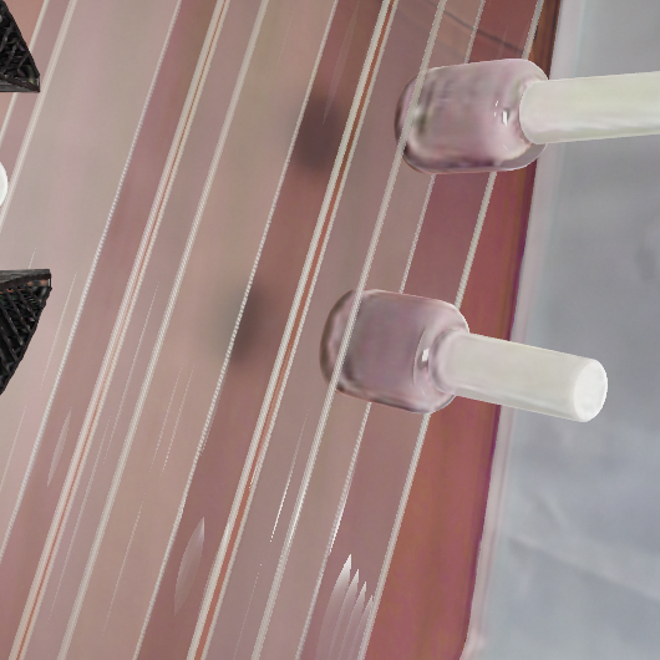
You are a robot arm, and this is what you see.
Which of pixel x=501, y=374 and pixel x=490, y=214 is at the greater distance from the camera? pixel x=490, y=214
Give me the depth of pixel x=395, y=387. 232 millimeters
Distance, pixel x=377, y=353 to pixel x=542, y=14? 237 millimeters
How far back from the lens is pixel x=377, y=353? 236 millimeters
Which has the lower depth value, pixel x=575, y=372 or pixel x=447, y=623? pixel x=575, y=372
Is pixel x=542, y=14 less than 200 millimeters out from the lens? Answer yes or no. no
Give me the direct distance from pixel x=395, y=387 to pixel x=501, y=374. 35 millimeters
